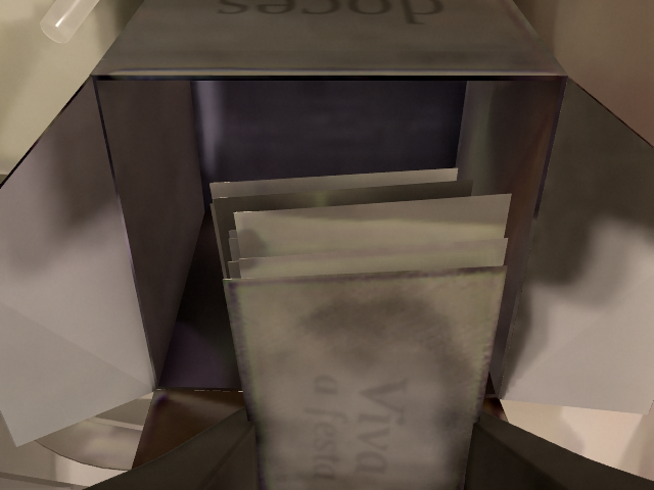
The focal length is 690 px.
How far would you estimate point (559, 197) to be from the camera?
11.7 cm

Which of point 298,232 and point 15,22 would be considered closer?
point 298,232

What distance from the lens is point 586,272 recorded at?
122 millimetres

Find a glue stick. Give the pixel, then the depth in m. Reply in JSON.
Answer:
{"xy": [57, 28], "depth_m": 0.163}

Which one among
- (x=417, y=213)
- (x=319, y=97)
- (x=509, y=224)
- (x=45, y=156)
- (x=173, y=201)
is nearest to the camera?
(x=417, y=213)

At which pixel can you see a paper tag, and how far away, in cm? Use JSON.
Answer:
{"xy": [330, 424], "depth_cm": 8.9}

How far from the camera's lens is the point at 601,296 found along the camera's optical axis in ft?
0.403

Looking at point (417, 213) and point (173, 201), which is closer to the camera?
point (417, 213)

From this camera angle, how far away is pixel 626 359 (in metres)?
0.126

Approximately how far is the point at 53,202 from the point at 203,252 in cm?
7.7

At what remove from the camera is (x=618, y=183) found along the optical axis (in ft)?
0.366

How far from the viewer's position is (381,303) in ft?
0.258

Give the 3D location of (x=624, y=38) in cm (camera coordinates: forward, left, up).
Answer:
(17.6, -7.6, 5.3)

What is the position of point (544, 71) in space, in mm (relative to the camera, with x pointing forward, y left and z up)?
(109, -34, 27)

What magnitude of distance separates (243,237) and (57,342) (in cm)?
5.9

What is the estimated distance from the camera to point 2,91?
0.183m

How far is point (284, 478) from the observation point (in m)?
0.095

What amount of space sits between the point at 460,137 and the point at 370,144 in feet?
0.080
